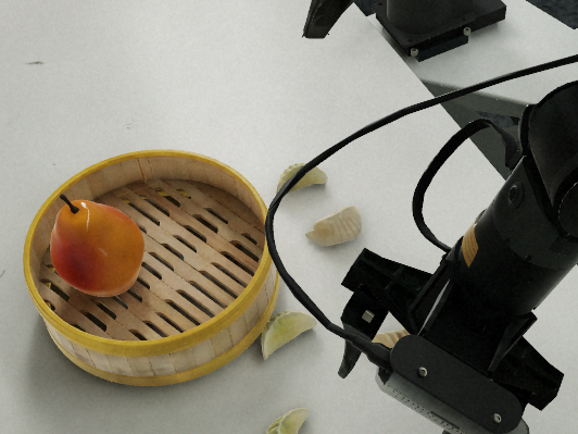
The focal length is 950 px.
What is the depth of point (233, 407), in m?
0.816
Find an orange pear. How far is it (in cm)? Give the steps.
Location: (101, 246)
Edges: (51, 238), (142, 260)
Size in the image = sqrt((142 - 51)^2 + (260 - 238)^2) = 94 px
Physical size: about 7.7 cm
Depth = focal length * physical size / size in the image = 950 * 7.7 / 94 = 77.8 cm
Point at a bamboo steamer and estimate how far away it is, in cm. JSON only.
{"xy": [229, 189], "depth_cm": 90.6}
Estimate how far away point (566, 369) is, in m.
0.838
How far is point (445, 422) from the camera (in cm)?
49.0
